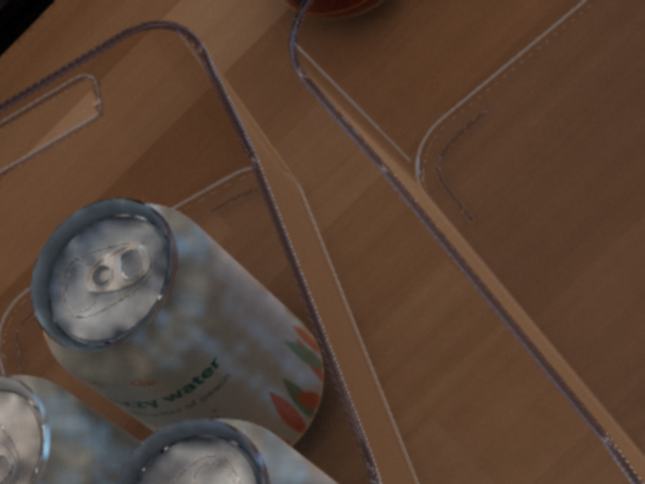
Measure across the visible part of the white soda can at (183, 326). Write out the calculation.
True size ≈ 6.4 cm
Opposite edges: (113, 403), (240, 266)
Size in pixels = √((240 - 113)² + (403 - 266)²) = 187 px
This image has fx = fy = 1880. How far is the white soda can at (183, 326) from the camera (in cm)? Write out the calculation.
Depth = focal length × true size / size in pixels = 1880 × 6.4 / 187 = 64.3 cm
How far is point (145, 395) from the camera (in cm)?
62.7
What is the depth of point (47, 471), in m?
0.604
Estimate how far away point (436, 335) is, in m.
0.695
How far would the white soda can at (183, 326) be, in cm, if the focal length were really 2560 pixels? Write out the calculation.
Depth = focal length × true size / size in pixels = 2560 × 6.4 / 187 = 87.6 cm
